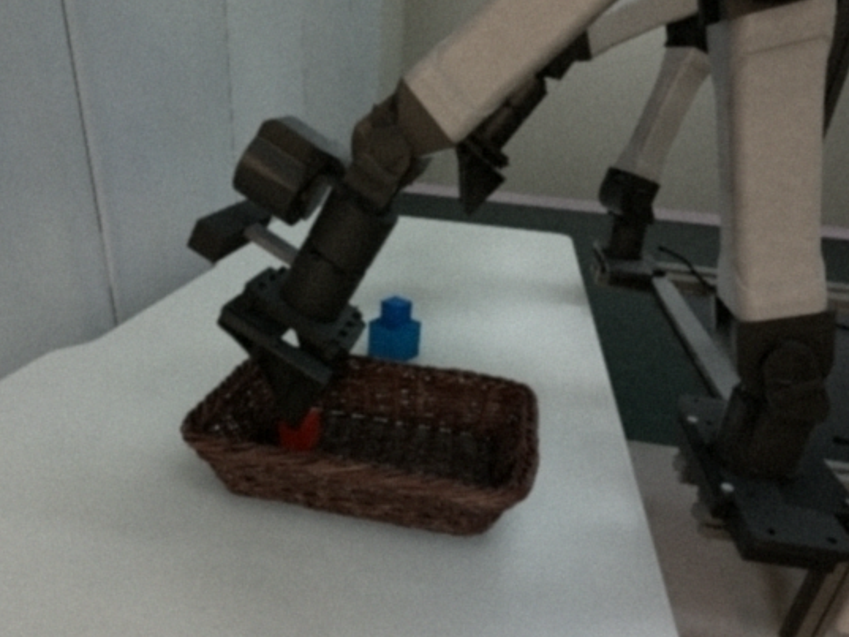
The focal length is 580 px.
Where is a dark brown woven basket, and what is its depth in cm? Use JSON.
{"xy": [334, 465], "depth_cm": 44.6}
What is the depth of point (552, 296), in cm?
104.1
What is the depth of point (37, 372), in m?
0.678
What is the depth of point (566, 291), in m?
1.070
